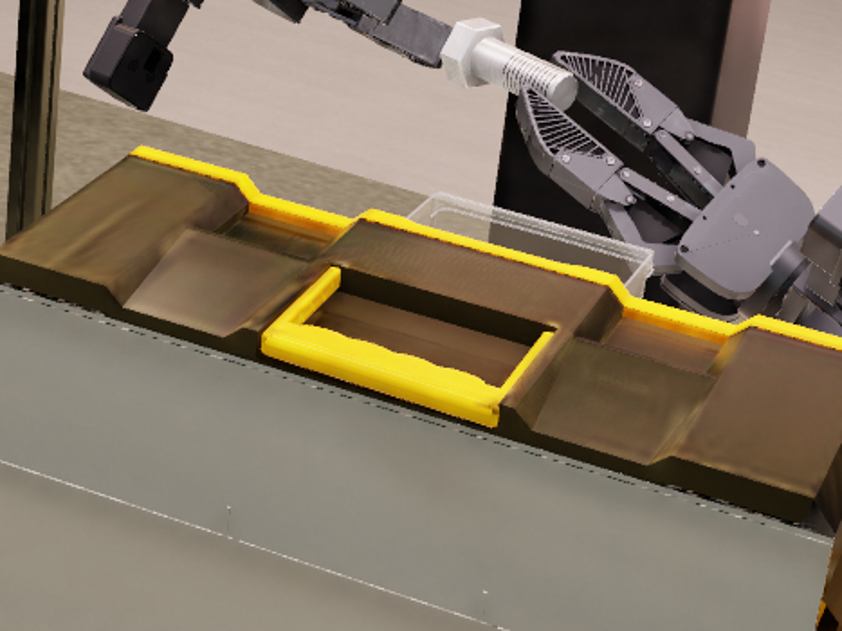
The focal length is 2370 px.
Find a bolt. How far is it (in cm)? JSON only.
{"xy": [514, 69], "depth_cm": 131.6}
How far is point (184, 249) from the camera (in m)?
1.091
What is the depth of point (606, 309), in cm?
107.7
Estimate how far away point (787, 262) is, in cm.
124.6
